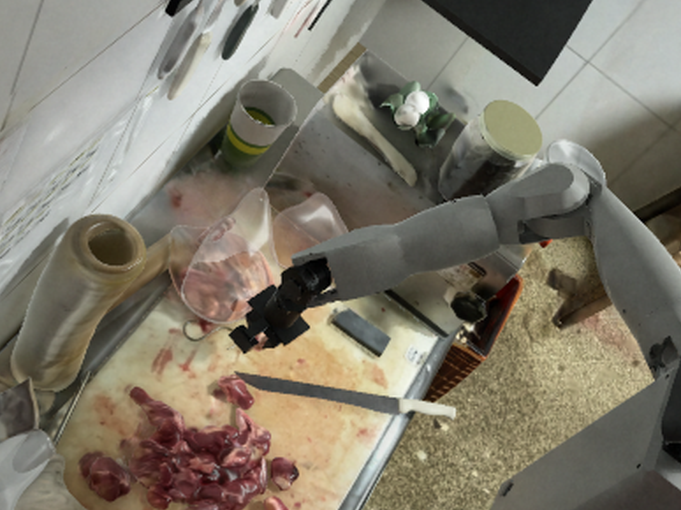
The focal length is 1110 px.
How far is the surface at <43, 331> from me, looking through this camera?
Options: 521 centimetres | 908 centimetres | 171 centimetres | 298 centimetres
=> 171 centimetres
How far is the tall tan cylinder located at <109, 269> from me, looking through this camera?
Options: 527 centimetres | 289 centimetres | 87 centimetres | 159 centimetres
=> 159 centimetres
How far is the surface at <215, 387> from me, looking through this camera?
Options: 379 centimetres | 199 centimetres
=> 199 centimetres
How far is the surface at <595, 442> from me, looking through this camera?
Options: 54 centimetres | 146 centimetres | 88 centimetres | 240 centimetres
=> 146 centimetres
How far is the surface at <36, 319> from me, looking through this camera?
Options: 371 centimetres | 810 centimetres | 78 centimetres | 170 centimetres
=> 170 centimetres
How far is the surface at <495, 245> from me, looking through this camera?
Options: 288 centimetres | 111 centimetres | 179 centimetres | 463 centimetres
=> 179 centimetres
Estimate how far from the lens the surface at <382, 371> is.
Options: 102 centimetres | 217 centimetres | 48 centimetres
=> 217 centimetres
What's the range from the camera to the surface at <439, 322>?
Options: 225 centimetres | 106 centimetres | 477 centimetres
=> 225 centimetres
